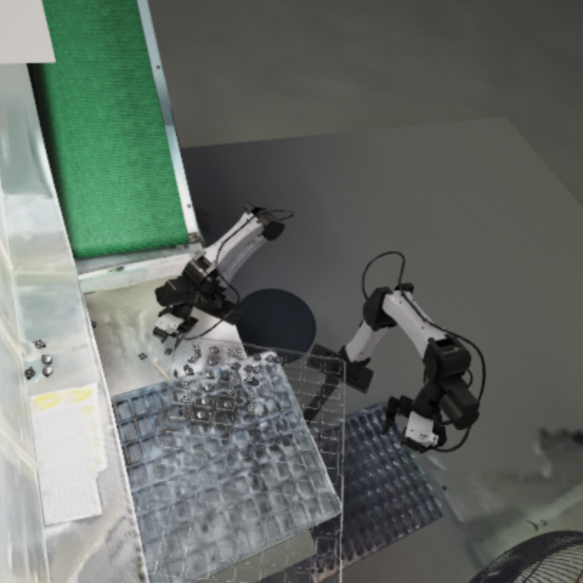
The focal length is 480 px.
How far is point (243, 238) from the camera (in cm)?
133.1
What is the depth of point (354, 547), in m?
1.522
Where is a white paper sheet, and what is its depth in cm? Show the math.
Position in the image: (75, 452)
Edges: (64, 390), (82, 518)
Size in pixels = sqrt((82 - 64)^2 + (518 - 390)^2) = 129 px
Actual size ≈ 24.1 cm
Distance = focal length * actual size / size in pixels = 480 * 24.1 / 129 = 89.7 cm
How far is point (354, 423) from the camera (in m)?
1.736
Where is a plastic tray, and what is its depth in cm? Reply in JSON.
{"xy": [190, 544], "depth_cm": 93.2}
